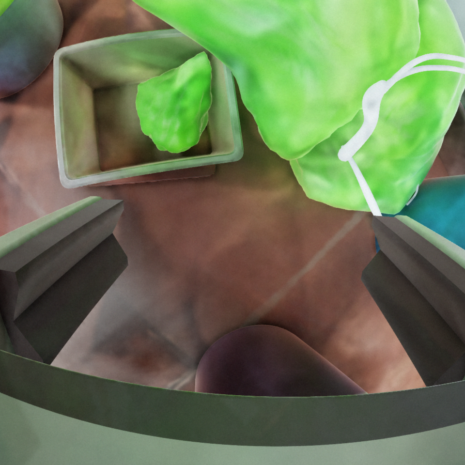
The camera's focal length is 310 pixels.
From the viewpoint of this photo, the tied bag at pixel (338, 44) is twenty-one centimetres away.
To reach the tied bag at pixel (338, 44), the hand has to go right.
The in-plane displacement between the gripper axis and the spot at pixel (74, 132) amounts to twenty centimetres left and four centimetres up.
The distance from the fingertips to the spot at pixel (22, 204) is forty-three centimetres.
Measured left/right from the fingertips, the spot at pixel (166, 264) sits twelve centimetres left.
Along the tool axis, the spot at pixel (74, 132) sits beyond the tool tip by twenty-two centimetres.
In the pointing direction, the distance still to close between the jaws and the spot at pixel (166, 264) is thirty centimetres.
